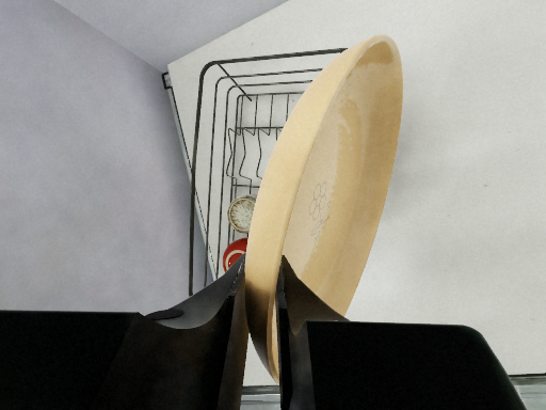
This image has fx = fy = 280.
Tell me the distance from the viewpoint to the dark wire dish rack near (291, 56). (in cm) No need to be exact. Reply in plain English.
Close to 40 centimetres.
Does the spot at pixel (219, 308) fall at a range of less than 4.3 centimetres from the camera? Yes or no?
no
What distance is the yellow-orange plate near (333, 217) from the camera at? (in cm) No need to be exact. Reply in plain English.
Somewhere near 22 centimetres.
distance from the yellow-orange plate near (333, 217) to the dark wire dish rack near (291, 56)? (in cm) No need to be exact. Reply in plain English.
The distance is about 29 centimetres.
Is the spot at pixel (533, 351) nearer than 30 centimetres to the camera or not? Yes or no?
no
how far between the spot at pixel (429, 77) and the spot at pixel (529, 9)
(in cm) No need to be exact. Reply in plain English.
It's about 15 centimetres.
